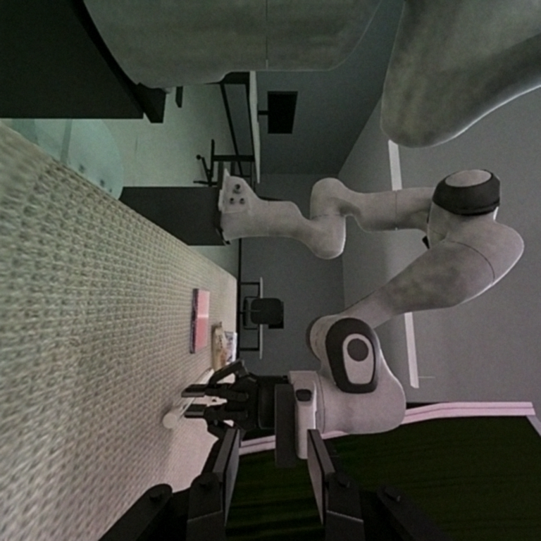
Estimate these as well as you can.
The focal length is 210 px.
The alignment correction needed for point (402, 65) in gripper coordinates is 5.3 inches right and 13.1 inches up.
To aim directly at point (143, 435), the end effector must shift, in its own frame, down.
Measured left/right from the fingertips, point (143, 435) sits 6.0 inches left.
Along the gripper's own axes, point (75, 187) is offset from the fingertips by 6.0 inches left, 7.0 inches up and 0.4 inches forward.
